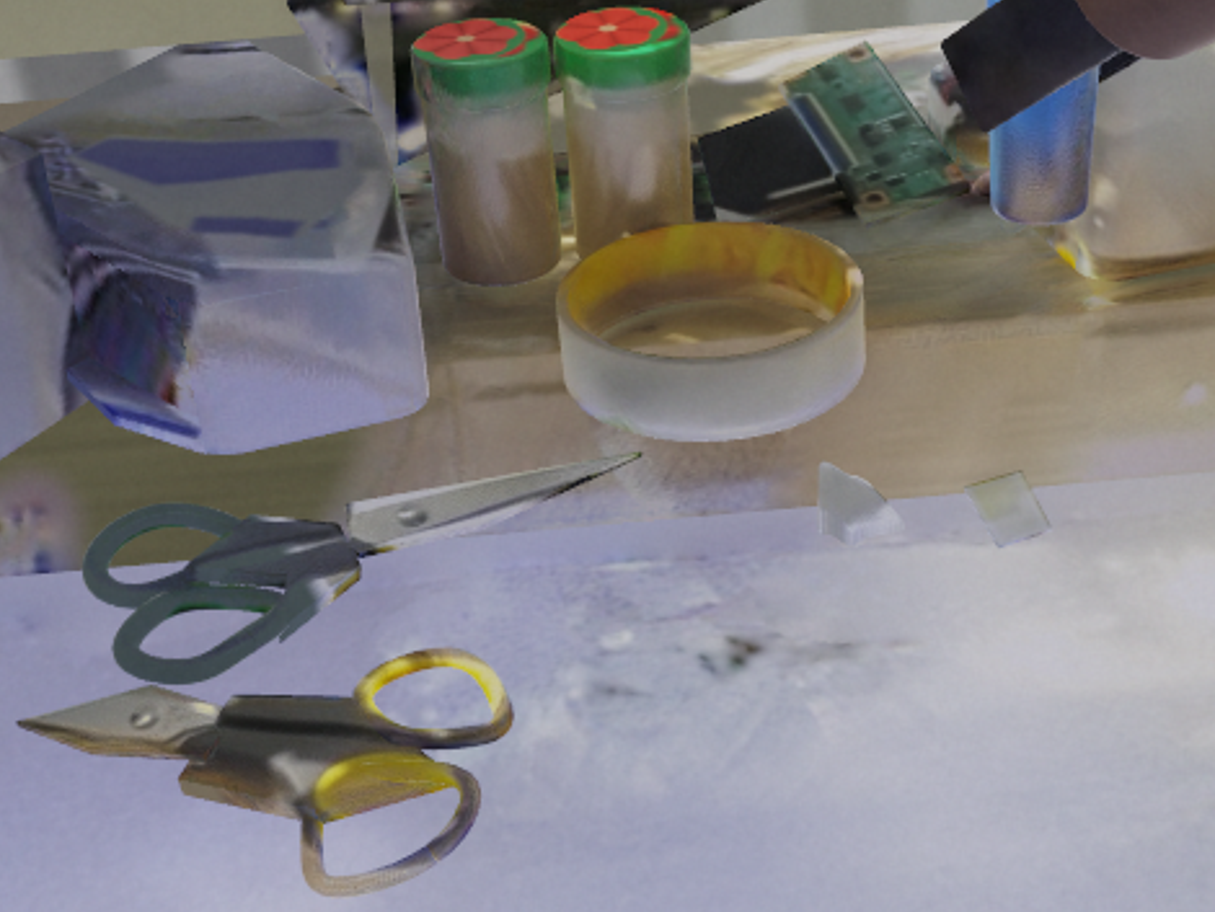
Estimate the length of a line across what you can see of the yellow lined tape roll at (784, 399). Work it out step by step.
Actual span ≈ 8.2 cm
Edges: (559, 331), (863, 331)
Span in pixels = 863 − 559 = 304 px
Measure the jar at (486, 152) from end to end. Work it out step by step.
Actual span ≈ 7.7 cm
Edges: (477, 18), (495, 286)
Span in pixels = √((495 − 477)² + (286 − 18)²) = 269 px
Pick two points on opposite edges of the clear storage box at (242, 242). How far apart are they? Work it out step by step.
Actual span ≈ 9.0 cm
Edges: (70, 282), (400, 206)
Span in pixels = √((400 − 70)² + (282 − 206)²) = 339 px
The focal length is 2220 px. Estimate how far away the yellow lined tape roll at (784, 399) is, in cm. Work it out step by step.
Depth = focal length × actual span ÷ span in pixels = 2220 × 8.2 ÷ 304 = 59.9 cm
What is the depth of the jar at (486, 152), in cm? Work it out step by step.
Depth = focal length × actual span ÷ span in pixels = 2220 × 7.7 ÷ 269 = 63.5 cm
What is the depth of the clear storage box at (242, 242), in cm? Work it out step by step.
Depth = focal length × actual span ÷ span in pixels = 2220 × 9.0 ÷ 339 = 58.9 cm
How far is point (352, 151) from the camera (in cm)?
63.5
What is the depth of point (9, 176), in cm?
56.3
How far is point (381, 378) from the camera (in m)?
0.593
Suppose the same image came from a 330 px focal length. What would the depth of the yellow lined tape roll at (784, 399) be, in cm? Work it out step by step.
Depth = focal length × actual span ÷ span in pixels = 330 × 8.2 ÷ 304 = 8.9 cm
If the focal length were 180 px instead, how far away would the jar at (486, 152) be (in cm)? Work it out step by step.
Depth = focal length × actual span ÷ span in pixels = 180 × 7.7 ÷ 269 = 5.2 cm
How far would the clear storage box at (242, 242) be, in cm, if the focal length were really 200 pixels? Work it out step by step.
Depth = focal length × actual span ÷ span in pixels = 200 × 9.0 ÷ 339 = 5.3 cm
